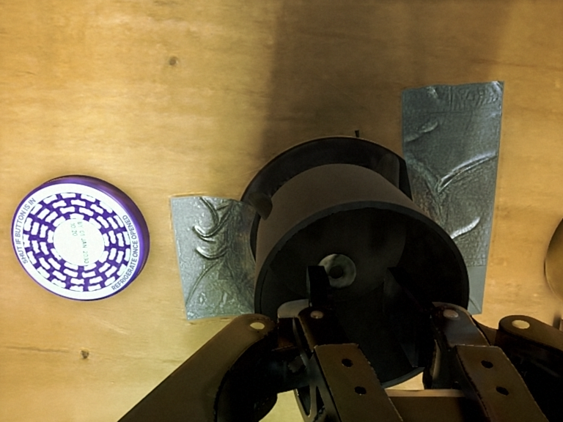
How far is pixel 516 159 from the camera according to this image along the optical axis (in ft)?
0.653

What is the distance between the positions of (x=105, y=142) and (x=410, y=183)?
14.9cm

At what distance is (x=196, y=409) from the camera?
8.3 centimetres

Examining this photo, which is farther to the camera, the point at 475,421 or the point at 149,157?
the point at 149,157

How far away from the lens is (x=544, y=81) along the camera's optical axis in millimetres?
188

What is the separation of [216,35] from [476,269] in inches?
7.04

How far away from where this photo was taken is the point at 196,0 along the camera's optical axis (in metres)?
0.176

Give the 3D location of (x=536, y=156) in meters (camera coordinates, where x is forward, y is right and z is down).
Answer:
(0.199, 0.127, -0.027)

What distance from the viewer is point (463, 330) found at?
0.112 meters

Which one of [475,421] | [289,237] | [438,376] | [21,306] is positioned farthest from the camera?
[21,306]

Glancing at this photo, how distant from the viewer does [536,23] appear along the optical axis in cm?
18.1

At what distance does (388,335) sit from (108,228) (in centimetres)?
14.4

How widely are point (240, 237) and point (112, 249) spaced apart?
0.214 ft

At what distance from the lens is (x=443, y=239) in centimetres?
13.8

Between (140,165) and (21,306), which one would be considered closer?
(140,165)

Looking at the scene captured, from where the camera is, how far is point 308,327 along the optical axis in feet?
0.374

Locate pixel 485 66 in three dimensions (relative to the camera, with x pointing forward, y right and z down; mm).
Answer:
(186, 95, -68)

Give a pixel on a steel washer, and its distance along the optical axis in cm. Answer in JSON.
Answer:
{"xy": [347, 271], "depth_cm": 20.8}
